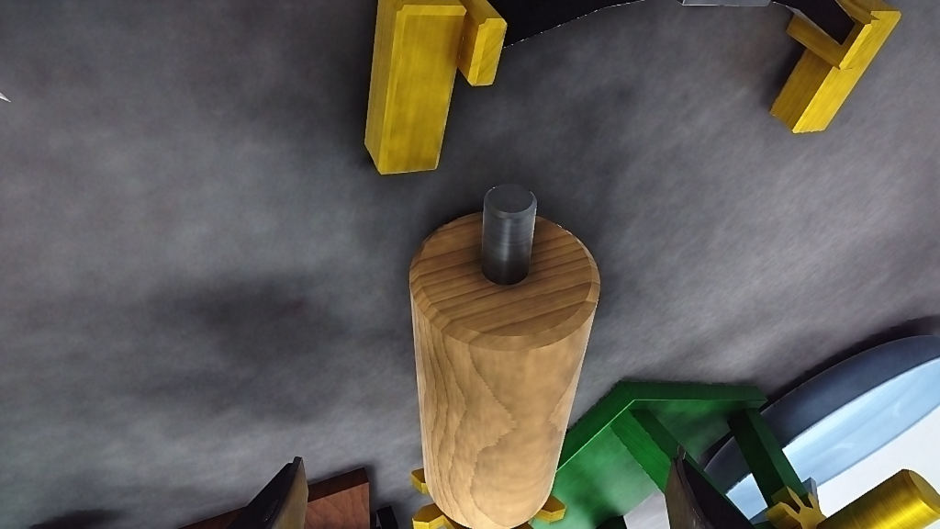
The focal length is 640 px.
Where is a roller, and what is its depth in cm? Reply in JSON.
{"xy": [486, 330], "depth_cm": 12.2}
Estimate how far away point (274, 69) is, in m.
0.104
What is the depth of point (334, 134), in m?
0.118
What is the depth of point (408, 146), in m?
0.108
